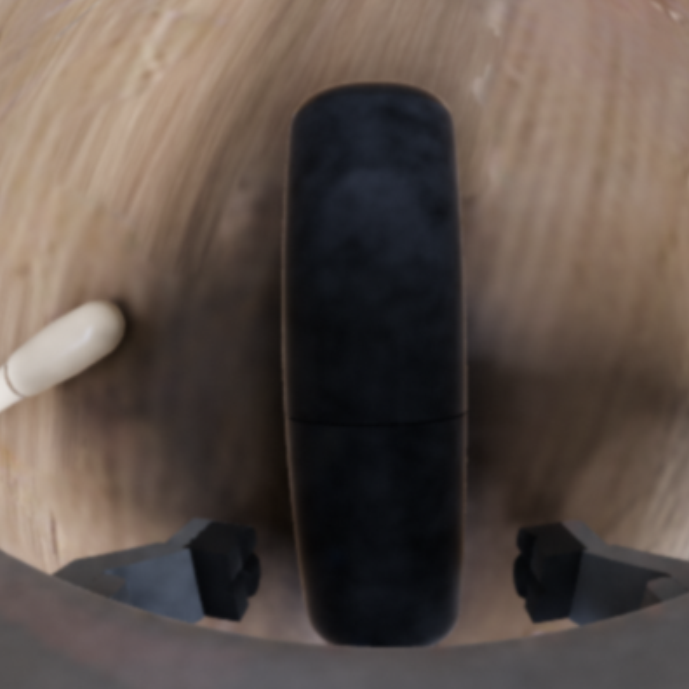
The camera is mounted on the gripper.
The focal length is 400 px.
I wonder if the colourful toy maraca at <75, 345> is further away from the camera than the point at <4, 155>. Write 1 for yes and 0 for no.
0

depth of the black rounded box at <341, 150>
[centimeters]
About 7.4 cm

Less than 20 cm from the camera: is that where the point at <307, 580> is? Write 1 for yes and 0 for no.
1

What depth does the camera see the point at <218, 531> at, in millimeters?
About 79 mm

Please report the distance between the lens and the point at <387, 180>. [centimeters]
About 7.4 cm

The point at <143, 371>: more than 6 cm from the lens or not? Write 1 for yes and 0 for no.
1

